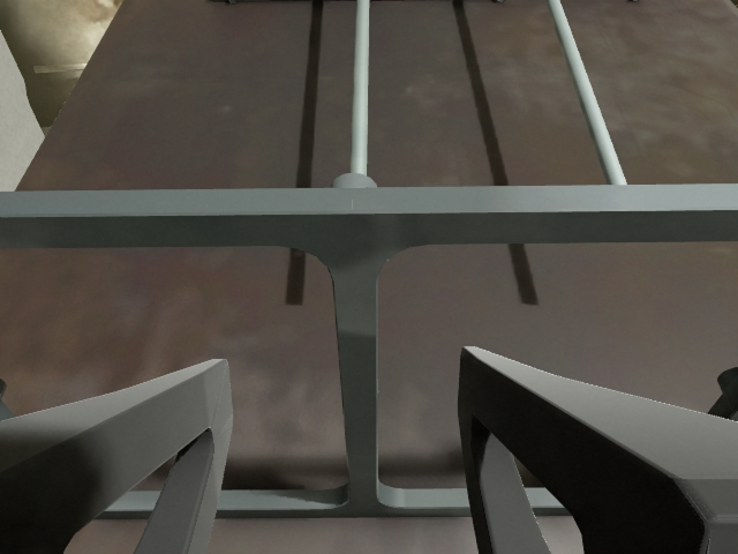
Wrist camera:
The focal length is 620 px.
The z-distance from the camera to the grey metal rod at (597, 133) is 32.4 centimetres.
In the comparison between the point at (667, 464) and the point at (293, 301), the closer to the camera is the point at (667, 464).
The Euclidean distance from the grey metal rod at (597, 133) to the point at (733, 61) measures 28.5 centimetres.
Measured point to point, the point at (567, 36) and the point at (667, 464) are 38.7 centimetres apart.
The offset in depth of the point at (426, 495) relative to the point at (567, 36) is -11.7 centimetres.
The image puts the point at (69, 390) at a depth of 31.3 centimetres.
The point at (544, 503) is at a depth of 26.1 centimetres.
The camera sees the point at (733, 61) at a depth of 51.6 centimetres.
